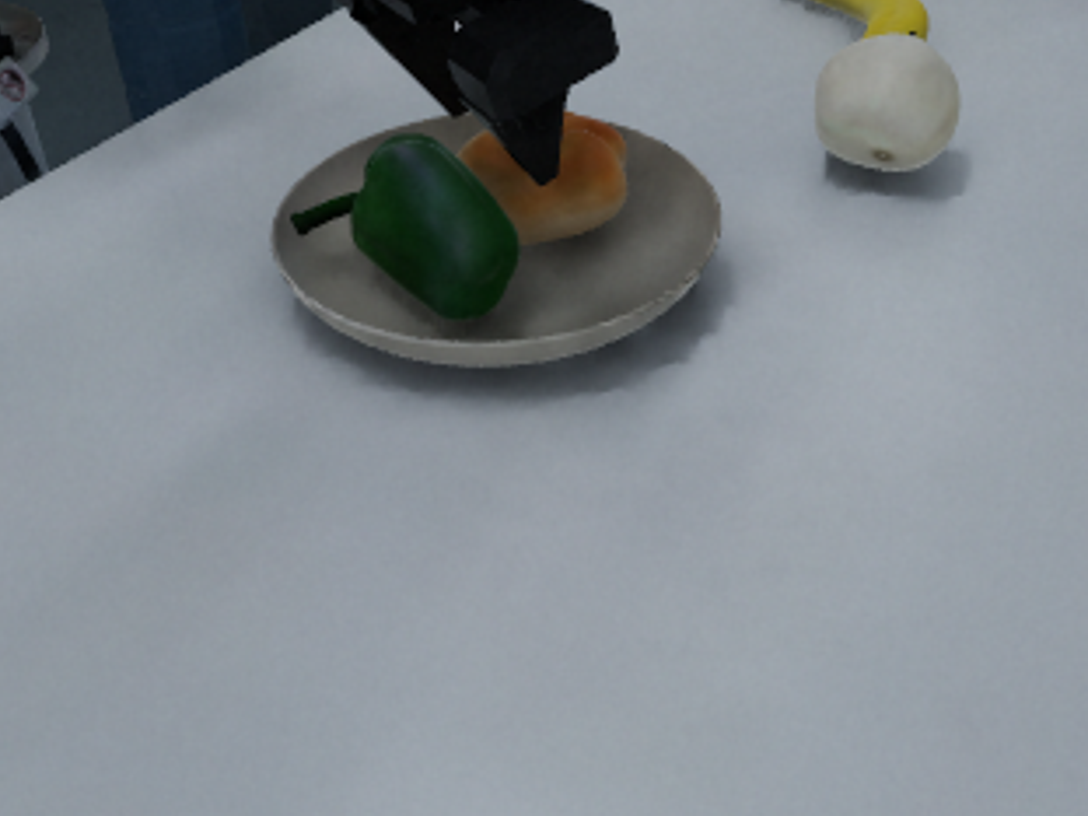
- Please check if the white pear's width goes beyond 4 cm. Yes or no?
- Yes
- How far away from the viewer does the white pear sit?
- 56.7 cm
